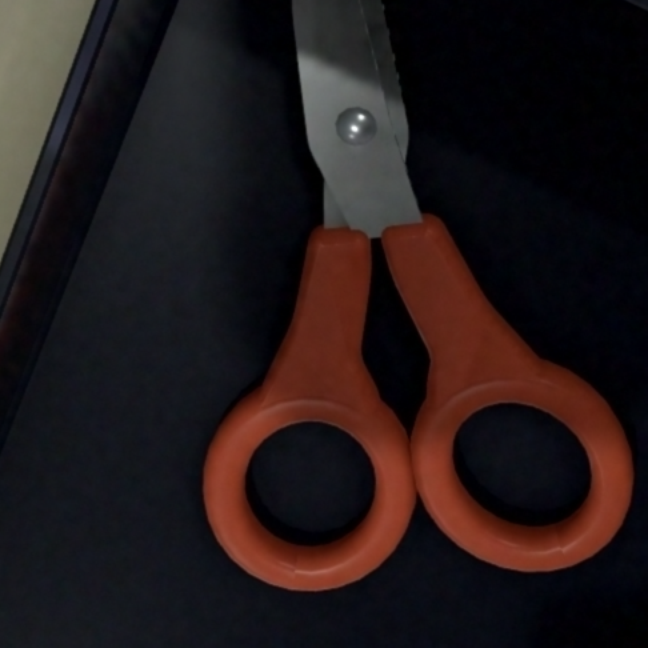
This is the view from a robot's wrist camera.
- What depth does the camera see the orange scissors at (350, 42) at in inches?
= 6.5
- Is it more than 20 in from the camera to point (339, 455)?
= Nope.
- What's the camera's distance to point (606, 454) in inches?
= 7.3
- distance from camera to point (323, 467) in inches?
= 7.7
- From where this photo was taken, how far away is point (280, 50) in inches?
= 6.7
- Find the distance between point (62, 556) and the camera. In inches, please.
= 8.1
